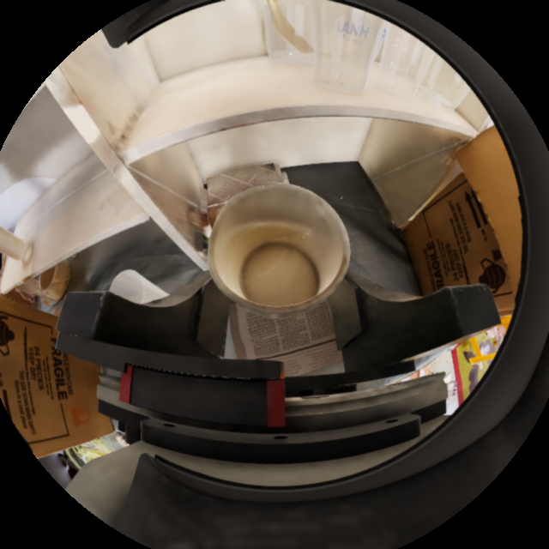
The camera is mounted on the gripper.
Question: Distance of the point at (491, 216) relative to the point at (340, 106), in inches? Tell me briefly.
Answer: Looks like 8.8in.

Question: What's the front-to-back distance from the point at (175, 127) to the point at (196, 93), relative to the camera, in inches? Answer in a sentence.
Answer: Depth difference is 0.9in.

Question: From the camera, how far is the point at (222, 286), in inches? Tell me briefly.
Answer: Depth: 3.7in.

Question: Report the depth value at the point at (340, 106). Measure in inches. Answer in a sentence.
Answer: It's 4.8in away.

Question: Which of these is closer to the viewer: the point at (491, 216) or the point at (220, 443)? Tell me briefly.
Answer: the point at (220, 443)

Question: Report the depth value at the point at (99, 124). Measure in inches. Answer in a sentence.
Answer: The camera is 3.2in from the point at (99, 124).

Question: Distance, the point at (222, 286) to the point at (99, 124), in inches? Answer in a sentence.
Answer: That's roughly 5.9in.

